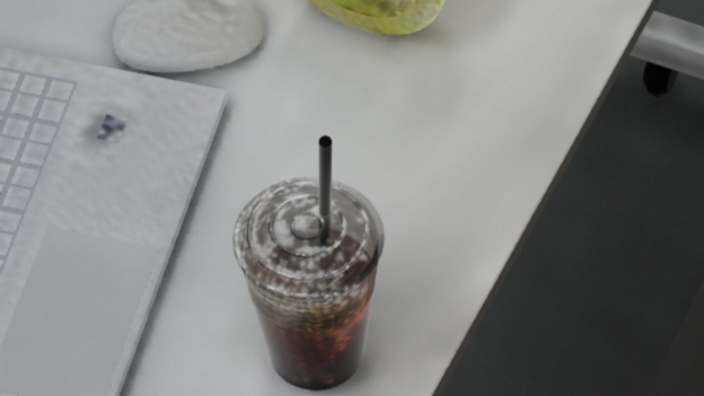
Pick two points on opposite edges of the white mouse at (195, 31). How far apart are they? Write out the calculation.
Actual size ≈ 9.9 cm
Edge pixels: (112, 31), (263, 31)
Apparent size = 263 - 112 = 151 px
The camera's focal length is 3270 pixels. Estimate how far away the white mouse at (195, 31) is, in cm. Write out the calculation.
Distance = focal length × actual size / apparent size = 3270 × 9.9 / 151 = 214.4 cm
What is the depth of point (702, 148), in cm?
296.3
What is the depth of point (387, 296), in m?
2.05
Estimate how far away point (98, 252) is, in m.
2.06
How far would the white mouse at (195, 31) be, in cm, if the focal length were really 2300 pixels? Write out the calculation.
Distance = focal length × actual size / apparent size = 2300 × 9.9 / 151 = 150.8 cm
